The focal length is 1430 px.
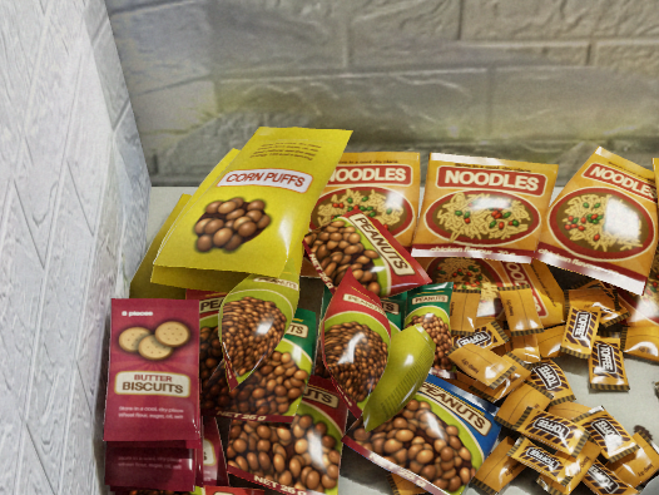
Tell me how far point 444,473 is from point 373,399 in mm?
73

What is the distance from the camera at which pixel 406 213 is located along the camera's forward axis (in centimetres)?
114.1

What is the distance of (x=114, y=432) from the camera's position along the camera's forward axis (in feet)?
3.144

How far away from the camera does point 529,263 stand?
3.823ft

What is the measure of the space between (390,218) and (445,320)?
0.318ft

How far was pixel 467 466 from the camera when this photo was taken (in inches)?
40.61

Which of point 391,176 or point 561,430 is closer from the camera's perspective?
point 561,430

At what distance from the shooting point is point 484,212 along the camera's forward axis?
1.127m

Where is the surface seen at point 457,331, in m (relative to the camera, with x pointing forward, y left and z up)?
(1.100, -0.098, -0.064)

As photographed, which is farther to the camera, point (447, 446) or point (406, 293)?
point (406, 293)

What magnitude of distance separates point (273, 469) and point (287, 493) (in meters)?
0.020

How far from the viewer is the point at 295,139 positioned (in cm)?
112.8

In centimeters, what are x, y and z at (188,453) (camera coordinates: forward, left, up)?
(101.0, 10.0, -14.5)

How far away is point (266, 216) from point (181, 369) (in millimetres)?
141

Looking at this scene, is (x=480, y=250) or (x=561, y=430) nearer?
(x=561, y=430)

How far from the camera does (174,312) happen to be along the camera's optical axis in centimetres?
102.4

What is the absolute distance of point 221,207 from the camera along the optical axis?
3.512 feet
